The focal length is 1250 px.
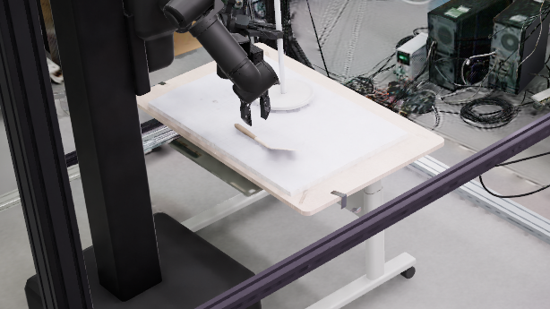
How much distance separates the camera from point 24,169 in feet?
8.110

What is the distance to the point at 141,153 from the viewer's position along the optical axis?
3868 millimetres

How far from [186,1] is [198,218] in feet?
4.548

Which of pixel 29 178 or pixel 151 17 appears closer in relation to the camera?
pixel 29 178

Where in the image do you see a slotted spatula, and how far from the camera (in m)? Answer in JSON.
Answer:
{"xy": [240, 127], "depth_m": 4.170}

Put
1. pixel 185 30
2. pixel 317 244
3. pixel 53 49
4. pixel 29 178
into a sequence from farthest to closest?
pixel 53 49 > pixel 185 30 > pixel 317 244 > pixel 29 178

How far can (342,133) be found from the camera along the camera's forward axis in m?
4.139

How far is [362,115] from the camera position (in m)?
4.222

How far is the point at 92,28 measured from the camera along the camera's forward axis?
3563 mm

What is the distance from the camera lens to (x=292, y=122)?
4.218 meters

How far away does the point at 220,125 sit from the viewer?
4.229 meters

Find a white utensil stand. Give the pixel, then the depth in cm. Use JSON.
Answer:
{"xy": [292, 90], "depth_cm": 436.4}

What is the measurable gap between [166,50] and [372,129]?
79.2 cm

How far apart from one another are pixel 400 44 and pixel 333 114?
1837 millimetres

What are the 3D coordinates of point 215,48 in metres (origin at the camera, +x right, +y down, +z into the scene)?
(-0.169, -0.300, 3.561)

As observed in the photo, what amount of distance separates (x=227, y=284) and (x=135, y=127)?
25.44 inches

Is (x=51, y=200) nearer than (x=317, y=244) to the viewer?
Yes

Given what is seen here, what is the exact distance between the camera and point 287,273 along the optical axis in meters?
2.956

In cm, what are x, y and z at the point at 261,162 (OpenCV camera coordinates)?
(-4.5, 2.6, 402.0)
